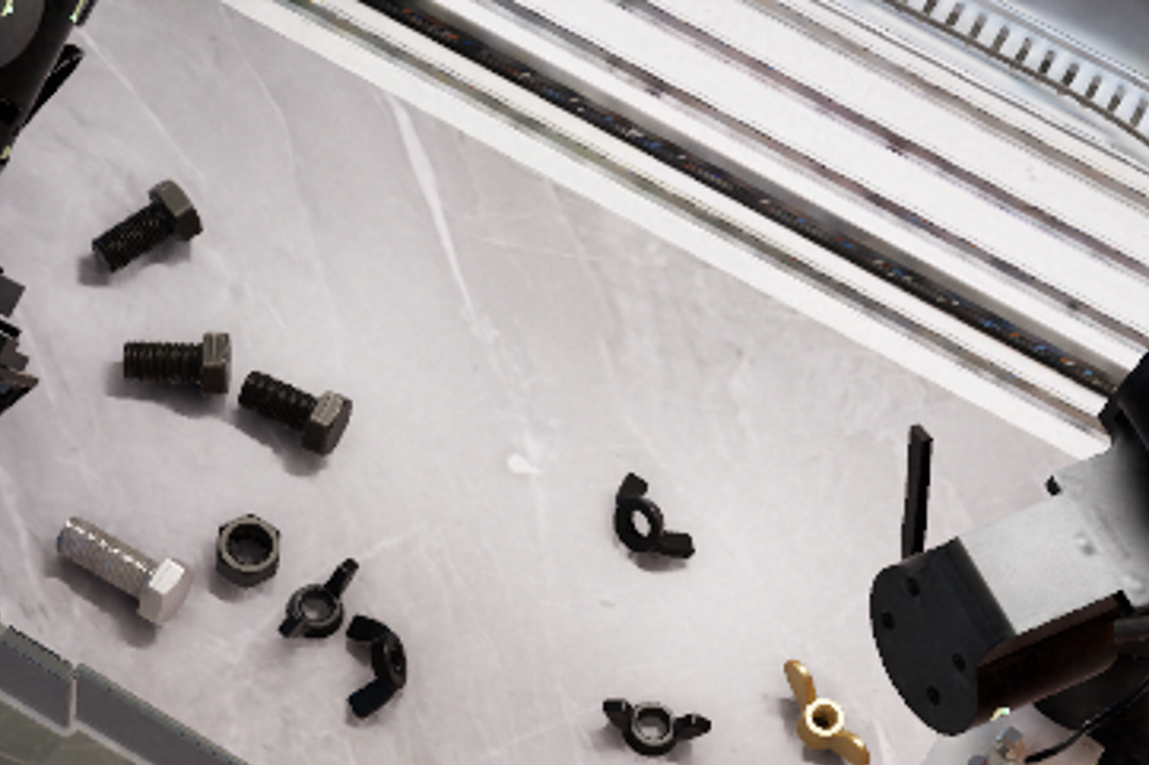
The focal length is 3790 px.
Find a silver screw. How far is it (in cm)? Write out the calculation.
Position in the image: (96, 544)
Opposite edges: (57, 536), (183, 599)
Size in the image = √((183 − 57)² + (599 − 536)²) = 141 px
Real size ≈ 5.3 cm
Depth = focal length × real size ÷ size in the image = 3790 × 5.3 ÷ 141 = 142.5 cm
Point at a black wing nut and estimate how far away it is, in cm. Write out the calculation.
Position in the image: (372, 693)
Opposite edges: (376, 619), (376, 710)
Size in the image = 710 − 619 = 91 px
Real size ≈ 3.6 cm
Depth = focal length × real size ÷ size in the image = 3790 × 3.6 ÷ 91 = 149.9 cm
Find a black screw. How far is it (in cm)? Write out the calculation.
Position in the image: (322, 439)
Opposite edges: (241, 389), (345, 430)
Size in the image = √((345 − 241)² + (430 − 389)²) = 112 px
Real size ≈ 4.3 cm
Depth = focal length × real size ÷ size in the image = 3790 × 4.3 ÷ 112 = 145.5 cm
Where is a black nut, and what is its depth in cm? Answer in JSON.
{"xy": [245, 576], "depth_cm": 142.4}
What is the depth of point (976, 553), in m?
1.182
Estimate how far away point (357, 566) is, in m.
1.428
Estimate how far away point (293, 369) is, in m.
1.477
